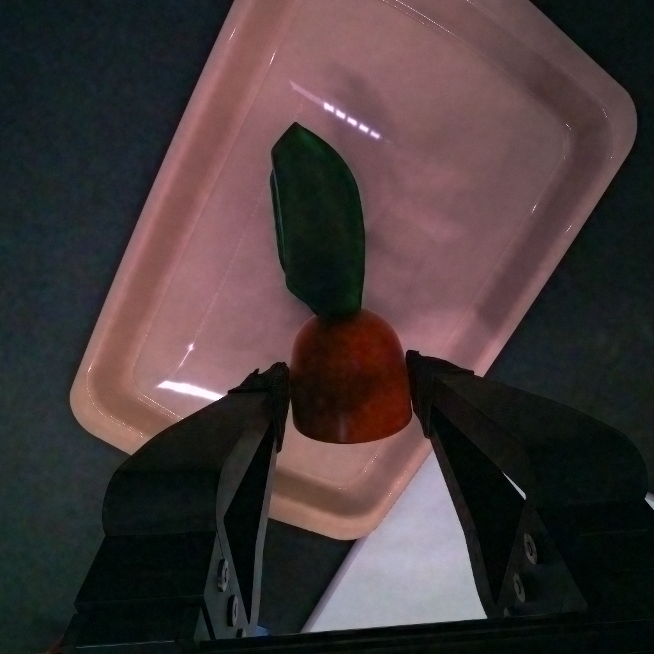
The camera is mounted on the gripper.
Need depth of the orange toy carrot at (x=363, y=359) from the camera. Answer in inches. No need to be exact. approx. 5 inches
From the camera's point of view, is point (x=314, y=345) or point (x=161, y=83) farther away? point (x=161, y=83)
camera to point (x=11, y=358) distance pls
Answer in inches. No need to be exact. approx. 7 inches
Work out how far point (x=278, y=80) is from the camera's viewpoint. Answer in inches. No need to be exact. approx. 6 inches
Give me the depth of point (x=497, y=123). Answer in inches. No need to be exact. approx. 6 inches
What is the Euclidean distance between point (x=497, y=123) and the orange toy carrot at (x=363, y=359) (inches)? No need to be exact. approx. 4 inches
